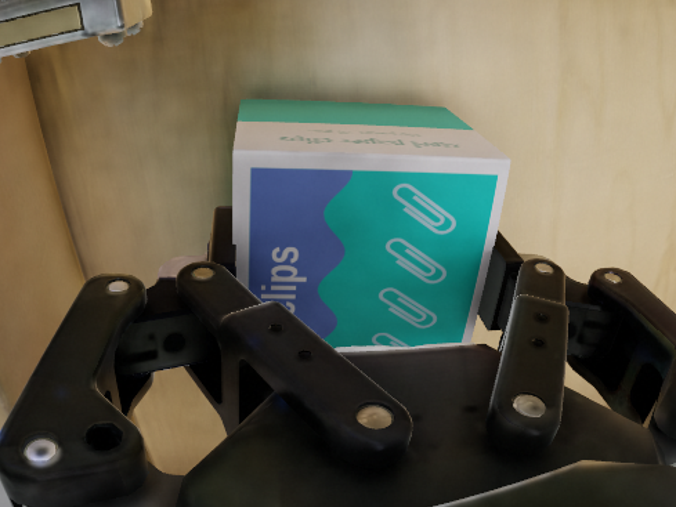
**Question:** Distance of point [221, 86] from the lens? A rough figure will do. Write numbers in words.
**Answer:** seven inches

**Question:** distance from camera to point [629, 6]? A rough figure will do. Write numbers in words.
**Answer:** seven inches

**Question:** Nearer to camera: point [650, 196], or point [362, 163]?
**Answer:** point [362, 163]

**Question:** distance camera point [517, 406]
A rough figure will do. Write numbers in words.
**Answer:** three inches

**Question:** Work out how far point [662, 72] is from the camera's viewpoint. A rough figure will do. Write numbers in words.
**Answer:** eight inches

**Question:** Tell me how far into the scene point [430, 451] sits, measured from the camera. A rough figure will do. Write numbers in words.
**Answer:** three inches

